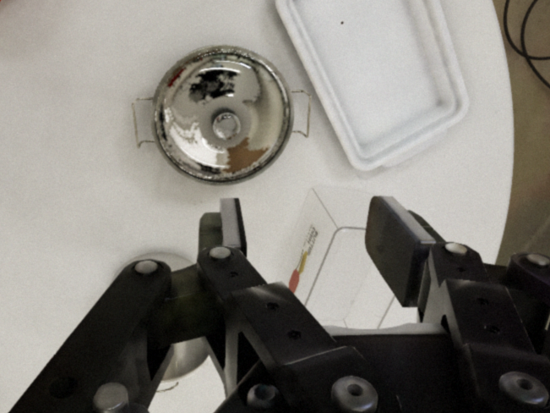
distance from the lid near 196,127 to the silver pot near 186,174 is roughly 3.9 centimetres
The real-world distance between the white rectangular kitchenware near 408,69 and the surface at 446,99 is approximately 4.0 centimetres.
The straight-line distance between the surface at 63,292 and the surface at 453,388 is 39.6 centimetres.
